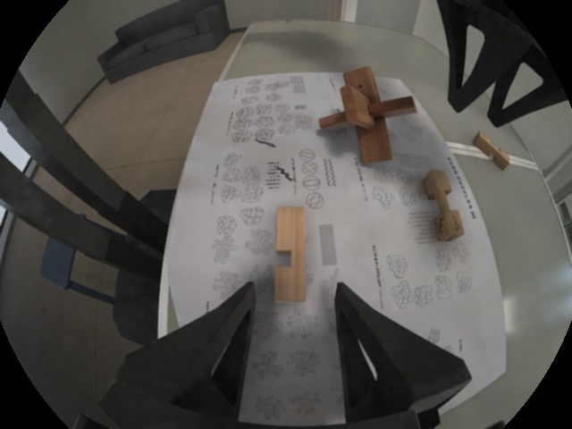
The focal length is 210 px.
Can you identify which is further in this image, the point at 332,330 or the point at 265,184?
the point at 265,184

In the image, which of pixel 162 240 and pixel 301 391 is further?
pixel 162 240

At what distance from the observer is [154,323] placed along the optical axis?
53.2 cm

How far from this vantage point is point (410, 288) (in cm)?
12.9

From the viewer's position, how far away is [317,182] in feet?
0.560

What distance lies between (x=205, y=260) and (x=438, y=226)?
188 mm

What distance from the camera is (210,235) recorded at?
15.4cm

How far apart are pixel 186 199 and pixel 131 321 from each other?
695 millimetres

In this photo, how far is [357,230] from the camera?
0.151 meters

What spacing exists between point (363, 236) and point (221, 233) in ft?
0.351

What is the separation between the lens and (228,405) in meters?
0.054

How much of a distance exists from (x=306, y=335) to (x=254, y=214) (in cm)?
9.5

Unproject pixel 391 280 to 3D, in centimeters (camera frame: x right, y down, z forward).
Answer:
(7.5, 4.7, 13.3)

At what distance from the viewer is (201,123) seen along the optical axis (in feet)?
0.705

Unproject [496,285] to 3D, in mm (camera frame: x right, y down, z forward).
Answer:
(198, 67, 118)

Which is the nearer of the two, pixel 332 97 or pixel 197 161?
pixel 197 161

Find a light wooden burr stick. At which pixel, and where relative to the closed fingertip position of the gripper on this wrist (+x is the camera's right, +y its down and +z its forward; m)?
[290,290], offset (-0.002, 0.004, 0.011)

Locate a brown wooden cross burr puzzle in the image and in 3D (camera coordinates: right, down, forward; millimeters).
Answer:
(408, 106), at (94, -82, 127)

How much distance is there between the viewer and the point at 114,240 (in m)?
0.299
